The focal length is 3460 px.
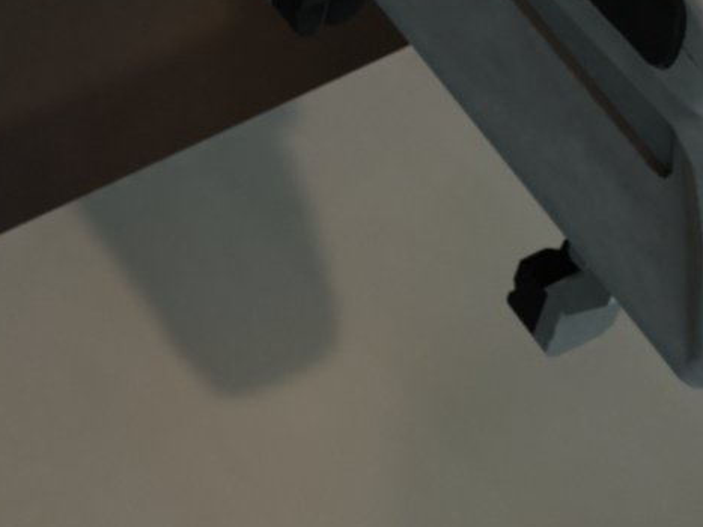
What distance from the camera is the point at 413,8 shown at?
0.662m

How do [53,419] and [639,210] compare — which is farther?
[53,419]

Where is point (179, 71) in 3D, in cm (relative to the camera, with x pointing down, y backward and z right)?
(-11.4, -205.3, -10.2)

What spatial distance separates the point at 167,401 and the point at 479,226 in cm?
11.7

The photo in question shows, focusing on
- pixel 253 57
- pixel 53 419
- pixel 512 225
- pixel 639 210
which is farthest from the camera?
pixel 253 57

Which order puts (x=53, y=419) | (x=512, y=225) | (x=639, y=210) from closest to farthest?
(x=639, y=210) < (x=53, y=419) < (x=512, y=225)

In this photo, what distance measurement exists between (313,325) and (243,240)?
0.035 meters

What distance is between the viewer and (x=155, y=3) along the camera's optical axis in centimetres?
208.3

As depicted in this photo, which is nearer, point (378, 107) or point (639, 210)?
point (639, 210)

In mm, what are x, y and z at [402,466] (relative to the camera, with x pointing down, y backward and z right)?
(56, -960, 14)

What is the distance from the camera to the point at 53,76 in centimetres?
203.4

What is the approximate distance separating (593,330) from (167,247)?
0.317m

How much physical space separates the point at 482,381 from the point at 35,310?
0.128 m

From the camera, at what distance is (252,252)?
3.274 ft

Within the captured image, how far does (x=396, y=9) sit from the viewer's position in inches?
26.29

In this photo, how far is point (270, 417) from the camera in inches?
37.90

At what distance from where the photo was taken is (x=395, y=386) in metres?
0.977

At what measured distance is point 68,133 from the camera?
2009 mm

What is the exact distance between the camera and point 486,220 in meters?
1.021

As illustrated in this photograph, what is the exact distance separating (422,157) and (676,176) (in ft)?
1.397

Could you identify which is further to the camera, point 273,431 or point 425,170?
point 425,170

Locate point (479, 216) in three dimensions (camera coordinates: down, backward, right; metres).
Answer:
(-0.014, -1.021, 0.038)

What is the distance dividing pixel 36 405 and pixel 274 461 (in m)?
0.067
